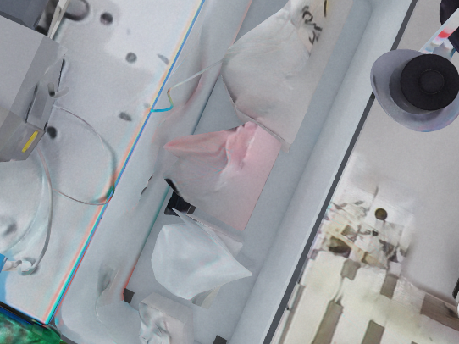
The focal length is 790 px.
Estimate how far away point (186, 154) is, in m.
1.549
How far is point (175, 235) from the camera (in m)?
1.477
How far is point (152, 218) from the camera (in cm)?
175.2
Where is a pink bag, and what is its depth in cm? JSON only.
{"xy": [240, 169], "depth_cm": 154.0}
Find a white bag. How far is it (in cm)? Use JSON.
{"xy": [276, 58], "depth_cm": 147.8}
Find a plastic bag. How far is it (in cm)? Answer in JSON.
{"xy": [203, 246], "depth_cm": 147.0}
